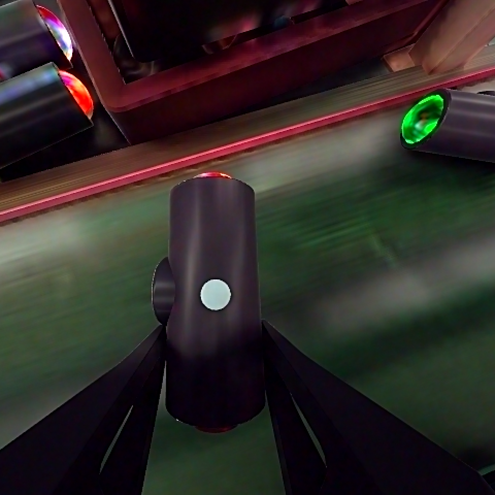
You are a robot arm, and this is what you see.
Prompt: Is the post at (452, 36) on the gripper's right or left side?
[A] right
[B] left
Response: A

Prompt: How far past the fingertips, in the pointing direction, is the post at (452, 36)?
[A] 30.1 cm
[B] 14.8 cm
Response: B

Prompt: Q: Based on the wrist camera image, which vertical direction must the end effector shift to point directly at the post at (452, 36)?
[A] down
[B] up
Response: B

